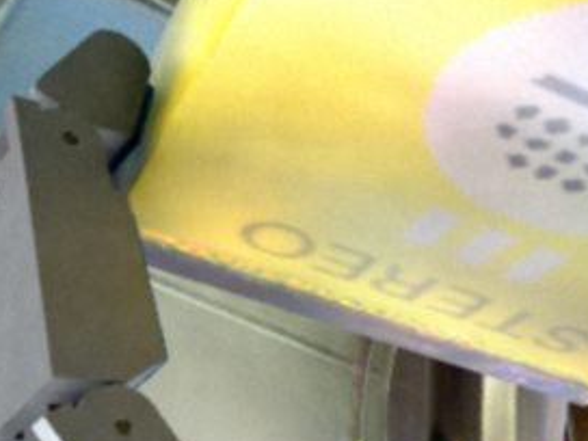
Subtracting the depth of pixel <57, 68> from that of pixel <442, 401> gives fifty-three centimetres.
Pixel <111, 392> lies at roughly sixteen centimetres from the camera.
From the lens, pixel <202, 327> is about seventy-six centimetres away.
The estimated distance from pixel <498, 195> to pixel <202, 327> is sixty centimetres.
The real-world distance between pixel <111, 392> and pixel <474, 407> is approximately fifty-seven centimetres.
